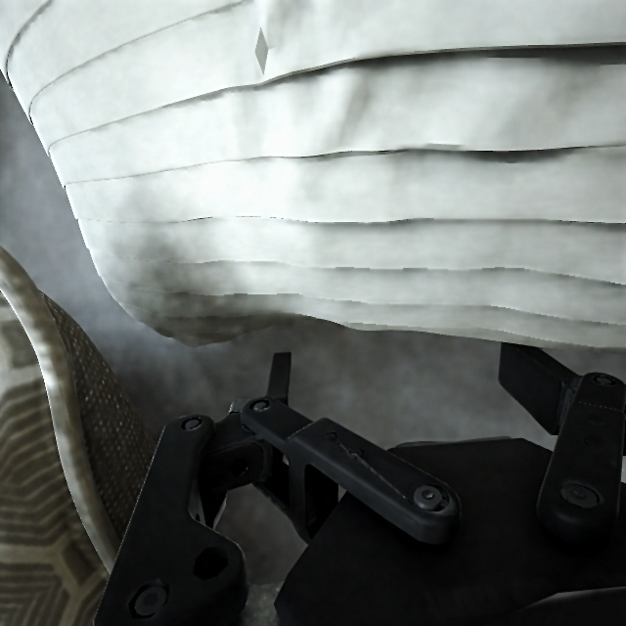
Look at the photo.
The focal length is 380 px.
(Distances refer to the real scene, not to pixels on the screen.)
straight-line distance the point at (x=602, y=272) to the point at (x=101, y=507) - 132 mm.
depth to the point at (x=597, y=179) - 65 mm.
the point at (x=410, y=63) distance to camera - 61 mm.
depth difference (the point at (x=101, y=507) farther than the point at (x=602, y=272)) - 24 mm.
camera-to-point at (x=357, y=61) distance - 62 mm.
viewer distance to the point at (x=386, y=519) - 74 mm.
the point at (x=67, y=455) camera distance - 92 mm.
spatial distance the point at (x=67, y=455) to the point at (x=597, y=179) - 126 mm.
